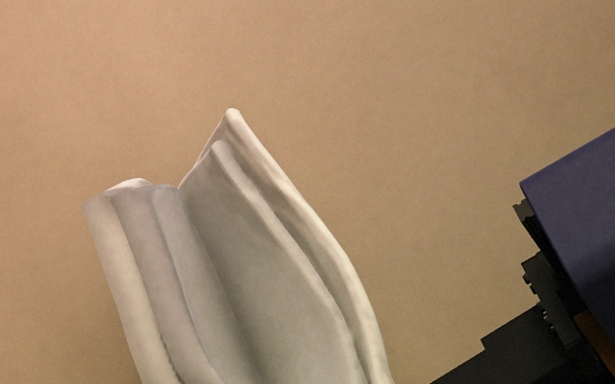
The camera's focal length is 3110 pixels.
Q1. Along the viewing direction, how far away is the folded white towel @ (304, 360)? No need to be exact.
A1. 109 cm

Q2. Along the viewing direction, how far away is the spot at pixel (191, 325)? No need to be exact.
A2. 106 cm

Q3. Along the viewing direction, how far away is the spot at pixel (413, 354)? No need to be exact.
A3. 115 cm

Q4. Along the viewing direction, how far away is the spot at pixel (424, 206)? No need to be exact.
A4. 117 cm

